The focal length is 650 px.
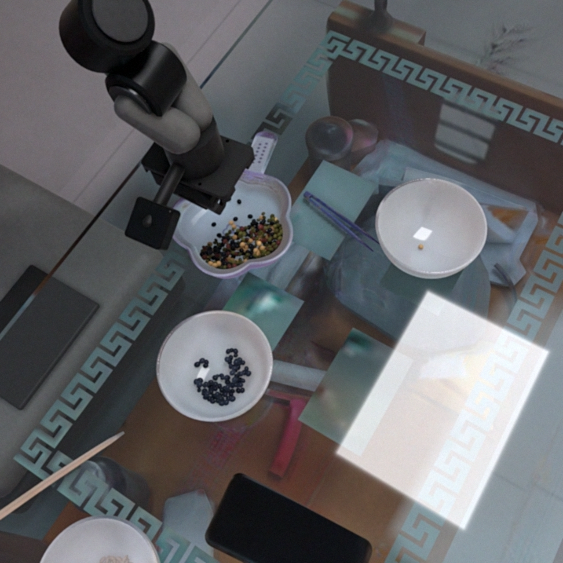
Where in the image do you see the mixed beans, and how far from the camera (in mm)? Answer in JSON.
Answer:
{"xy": [226, 259], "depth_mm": 772}

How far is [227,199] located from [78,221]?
21.91 inches

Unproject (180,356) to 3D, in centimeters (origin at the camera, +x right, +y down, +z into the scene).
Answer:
(-11.1, 8.2, 70.9)

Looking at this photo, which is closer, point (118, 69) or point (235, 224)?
point (118, 69)

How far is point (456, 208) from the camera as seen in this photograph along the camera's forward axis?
0.75 meters

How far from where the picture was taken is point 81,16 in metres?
0.50

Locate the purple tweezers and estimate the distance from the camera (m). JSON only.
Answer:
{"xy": [349, 223], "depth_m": 0.784}

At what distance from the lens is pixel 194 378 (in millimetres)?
714

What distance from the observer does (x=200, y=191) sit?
663 millimetres

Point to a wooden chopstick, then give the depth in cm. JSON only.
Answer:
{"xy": [15, 503], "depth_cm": 68.1}

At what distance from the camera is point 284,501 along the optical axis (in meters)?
0.65

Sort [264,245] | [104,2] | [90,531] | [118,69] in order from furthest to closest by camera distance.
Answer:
[264,245] → [90,531] → [118,69] → [104,2]

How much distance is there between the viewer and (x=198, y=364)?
71.5 centimetres

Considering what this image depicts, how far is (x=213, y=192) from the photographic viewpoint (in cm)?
64.3

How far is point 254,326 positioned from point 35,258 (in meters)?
0.57

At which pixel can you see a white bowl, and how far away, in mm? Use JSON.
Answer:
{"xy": [447, 240], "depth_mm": 759}

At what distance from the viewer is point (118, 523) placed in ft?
2.06

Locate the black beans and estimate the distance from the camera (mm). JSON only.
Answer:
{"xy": [238, 381], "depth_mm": 703}

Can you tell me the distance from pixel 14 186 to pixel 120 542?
740 millimetres

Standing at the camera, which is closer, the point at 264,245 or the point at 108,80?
the point at 108,80

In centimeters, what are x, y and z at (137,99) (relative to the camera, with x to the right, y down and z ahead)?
(-12.4, -15.7, 55.8)

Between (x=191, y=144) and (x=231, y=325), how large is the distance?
20.6 centimetres
